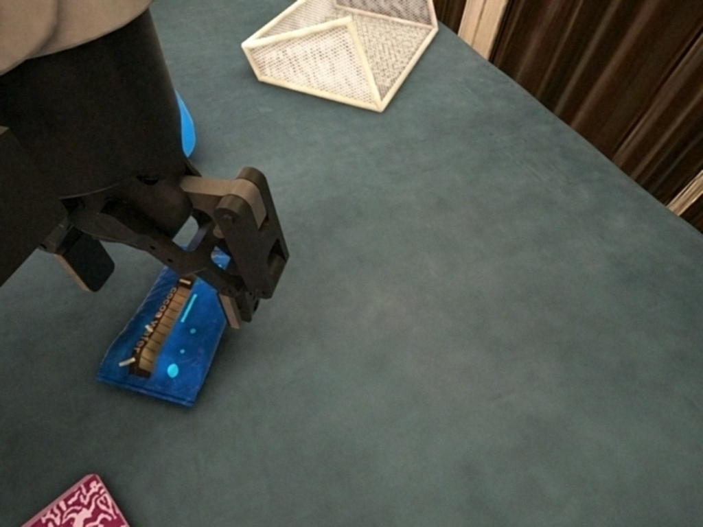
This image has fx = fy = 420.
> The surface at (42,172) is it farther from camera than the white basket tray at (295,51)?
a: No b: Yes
a
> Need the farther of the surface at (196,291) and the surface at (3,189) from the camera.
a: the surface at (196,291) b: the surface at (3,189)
a
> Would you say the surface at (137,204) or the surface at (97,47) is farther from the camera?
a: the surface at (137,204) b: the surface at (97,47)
a
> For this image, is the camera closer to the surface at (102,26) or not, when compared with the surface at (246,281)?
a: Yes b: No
a
